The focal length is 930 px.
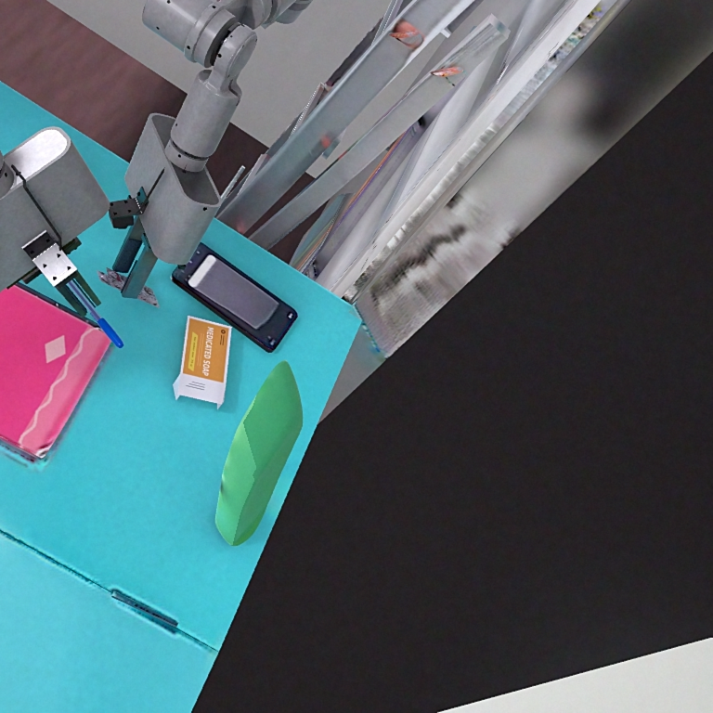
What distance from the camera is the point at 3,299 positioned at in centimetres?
109.5

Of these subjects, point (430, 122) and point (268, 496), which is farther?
point (430, 122)

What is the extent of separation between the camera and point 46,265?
0.876m

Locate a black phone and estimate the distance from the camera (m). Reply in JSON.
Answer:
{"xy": [265, 306], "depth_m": 1.257}

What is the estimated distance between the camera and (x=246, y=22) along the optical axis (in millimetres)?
1006

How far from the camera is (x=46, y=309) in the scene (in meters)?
1.115

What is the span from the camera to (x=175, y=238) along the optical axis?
100.6 cm

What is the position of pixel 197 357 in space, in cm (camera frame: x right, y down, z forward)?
(-19.6, 0.2, 114.6)

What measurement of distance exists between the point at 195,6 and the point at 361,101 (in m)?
0.296

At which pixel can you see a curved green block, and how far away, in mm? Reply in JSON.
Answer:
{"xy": [272, 441], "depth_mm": 968}

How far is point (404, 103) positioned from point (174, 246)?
0.357 meters

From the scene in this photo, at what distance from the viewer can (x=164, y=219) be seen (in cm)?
100.8

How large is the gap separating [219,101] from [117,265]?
0.275 metres

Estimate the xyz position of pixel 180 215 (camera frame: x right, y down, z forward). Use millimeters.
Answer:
(-187, -149, 989)

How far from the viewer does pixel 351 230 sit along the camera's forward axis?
1749 mm

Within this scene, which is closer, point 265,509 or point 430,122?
point 265,509

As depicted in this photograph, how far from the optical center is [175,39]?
94.0 centimetres

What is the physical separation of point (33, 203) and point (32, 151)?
0.155 ft

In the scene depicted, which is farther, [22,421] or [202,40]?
[22,421]
